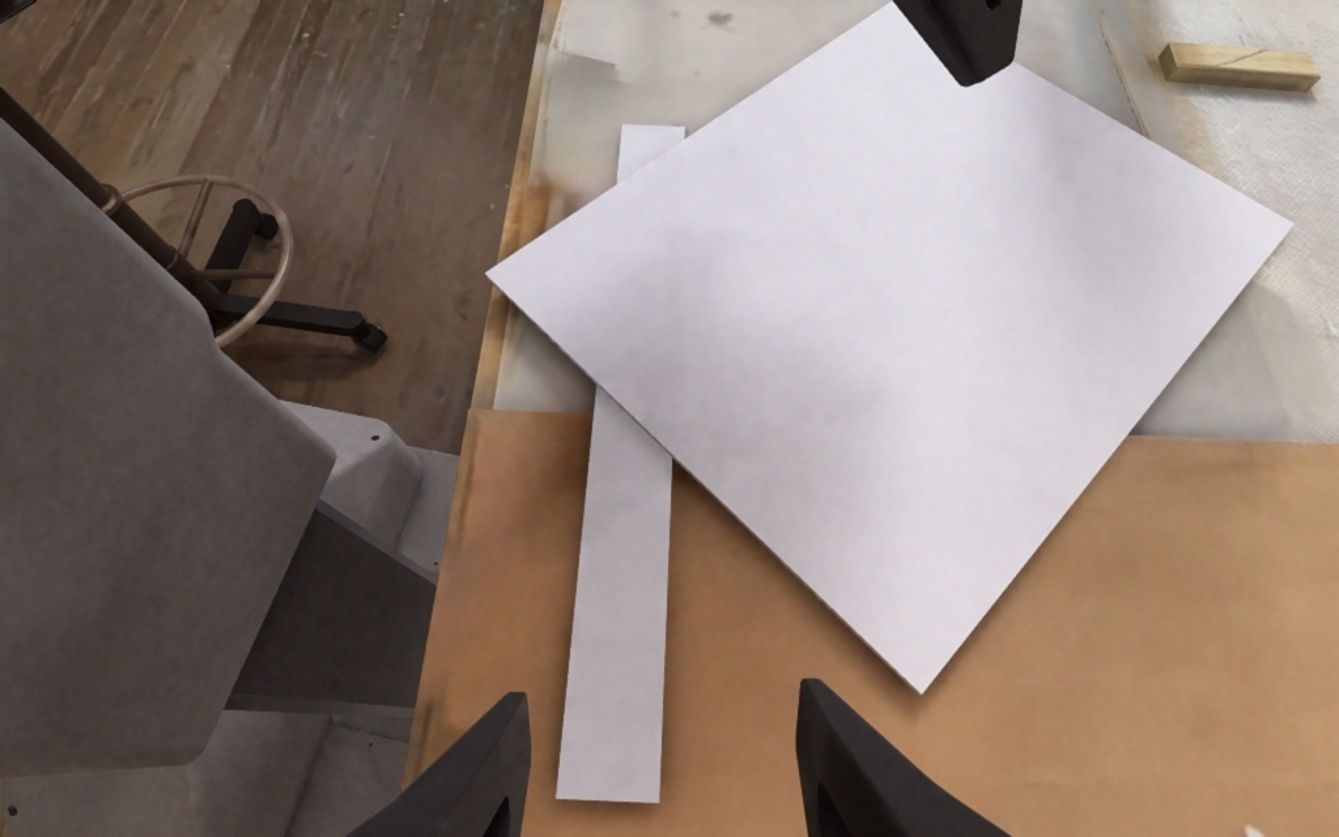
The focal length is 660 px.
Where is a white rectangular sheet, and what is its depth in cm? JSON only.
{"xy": [874, 436], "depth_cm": 19.1}
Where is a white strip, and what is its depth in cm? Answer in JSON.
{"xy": [632, 712], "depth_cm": 15.9}
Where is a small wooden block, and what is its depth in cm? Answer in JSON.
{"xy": [1241, 67], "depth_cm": 26.1}
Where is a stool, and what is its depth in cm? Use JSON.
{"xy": [109, 202], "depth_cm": 92.3}
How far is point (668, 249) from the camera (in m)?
0.22
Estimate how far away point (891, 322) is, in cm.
20.9
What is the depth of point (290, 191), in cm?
141.0
